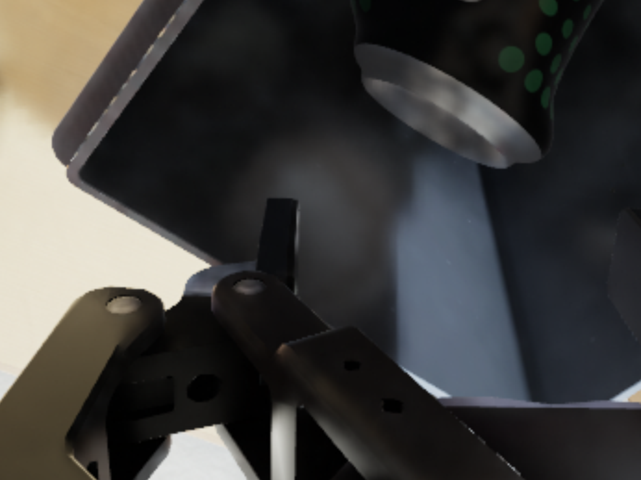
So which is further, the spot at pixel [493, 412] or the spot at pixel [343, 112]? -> The spot at pixel [343, 112] is deeper.
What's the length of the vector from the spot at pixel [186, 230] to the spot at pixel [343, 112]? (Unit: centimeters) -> ~9.8cm
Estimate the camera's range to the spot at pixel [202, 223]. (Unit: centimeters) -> The spot at pixel [202, 223] sits about 17.0cm away.
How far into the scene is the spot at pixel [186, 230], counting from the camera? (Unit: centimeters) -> Roughly 16.5cm from the viewpoint.
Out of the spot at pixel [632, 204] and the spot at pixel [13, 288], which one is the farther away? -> Farther: the spot at pixel [13, 288]
